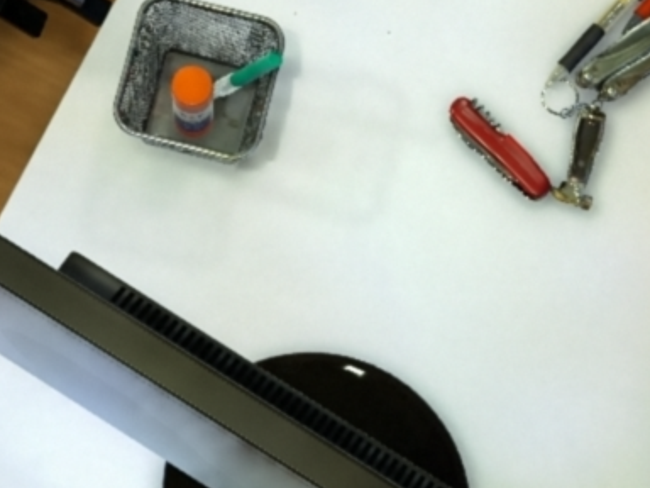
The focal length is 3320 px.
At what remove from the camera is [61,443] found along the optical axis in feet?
7.365

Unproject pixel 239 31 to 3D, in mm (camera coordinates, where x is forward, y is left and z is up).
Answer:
(2296, 59, 147)

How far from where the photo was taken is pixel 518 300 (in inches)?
89.41

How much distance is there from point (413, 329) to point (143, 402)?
380 mm

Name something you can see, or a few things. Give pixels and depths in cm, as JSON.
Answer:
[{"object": "black monitor", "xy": [364, 451], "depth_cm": 188.6}, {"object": "multitool", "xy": [616, 61], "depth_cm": 228.2}, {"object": "black mesh pen holder", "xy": [246, 116], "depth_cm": 228.3}]

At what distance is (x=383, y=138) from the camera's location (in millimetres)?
2287

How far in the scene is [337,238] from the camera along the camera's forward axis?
7.461 feet

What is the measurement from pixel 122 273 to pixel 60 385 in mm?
182

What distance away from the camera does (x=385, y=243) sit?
89.55 inches

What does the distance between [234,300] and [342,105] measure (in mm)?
155

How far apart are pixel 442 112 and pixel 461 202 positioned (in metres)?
0.064

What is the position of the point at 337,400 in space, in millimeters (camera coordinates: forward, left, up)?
(2235, -9, -105)

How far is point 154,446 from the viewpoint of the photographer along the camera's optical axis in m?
2.098

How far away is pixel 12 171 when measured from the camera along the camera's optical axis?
3.020 meters

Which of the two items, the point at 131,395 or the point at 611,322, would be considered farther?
the point at 611,322

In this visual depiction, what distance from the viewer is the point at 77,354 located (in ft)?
6.248

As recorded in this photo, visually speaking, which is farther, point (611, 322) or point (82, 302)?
point (611, 322)

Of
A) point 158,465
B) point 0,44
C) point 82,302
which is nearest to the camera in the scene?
point 82,302
